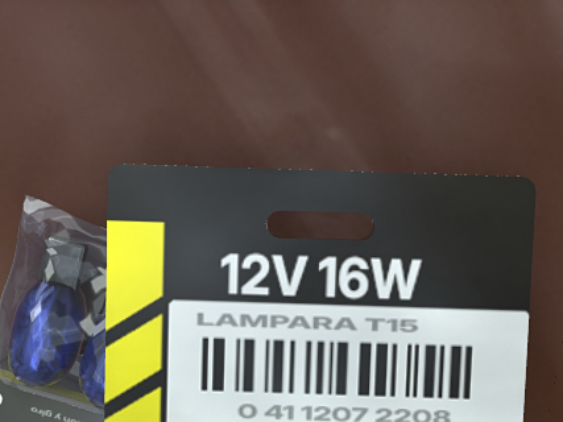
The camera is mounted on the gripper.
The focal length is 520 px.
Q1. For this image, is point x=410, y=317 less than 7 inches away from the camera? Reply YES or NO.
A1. YES

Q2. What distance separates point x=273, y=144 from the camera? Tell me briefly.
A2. Approximately 4.8 inches.

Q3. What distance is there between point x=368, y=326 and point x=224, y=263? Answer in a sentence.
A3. I'd say 0.8 inches.

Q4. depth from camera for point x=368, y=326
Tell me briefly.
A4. About 2.8 inches.

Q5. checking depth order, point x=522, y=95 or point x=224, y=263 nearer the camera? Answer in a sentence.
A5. That would be point x=224, y=263.

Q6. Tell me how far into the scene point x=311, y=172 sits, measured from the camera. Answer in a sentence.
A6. It's roughly 2.8 inches from the lens.

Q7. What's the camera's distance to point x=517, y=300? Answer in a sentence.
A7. The camera is 2.8 inches from point x=517, y=300.

